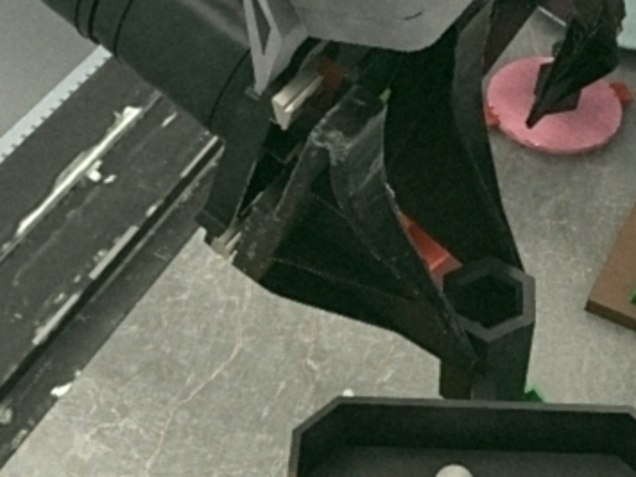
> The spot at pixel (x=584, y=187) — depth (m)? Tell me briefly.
Somewhere near 0.849 m.
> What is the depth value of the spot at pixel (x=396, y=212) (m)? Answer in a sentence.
It's about 0.352 m away.
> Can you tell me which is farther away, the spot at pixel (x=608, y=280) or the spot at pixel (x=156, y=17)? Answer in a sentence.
The spot at pixel (x=608, y=280) is more distant.
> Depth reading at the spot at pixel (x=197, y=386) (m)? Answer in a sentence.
The depth is 0.722 m.
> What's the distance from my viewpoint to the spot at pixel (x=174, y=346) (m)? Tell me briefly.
Estimated at 0.741 m.
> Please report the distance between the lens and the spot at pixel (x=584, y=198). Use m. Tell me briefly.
Approximately 0.841 m.
